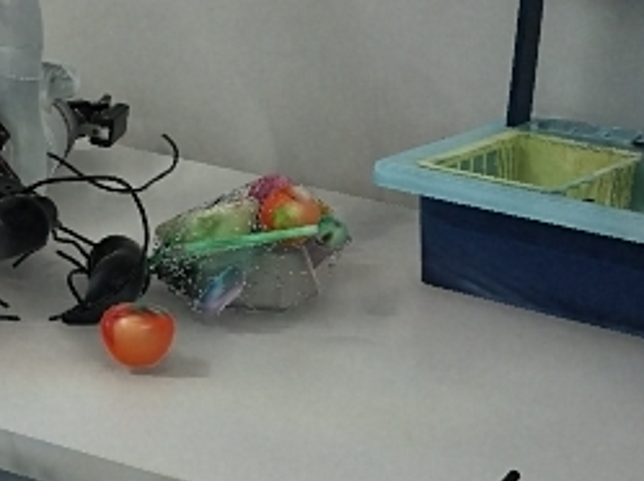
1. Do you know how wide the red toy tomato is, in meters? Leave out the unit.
0.05
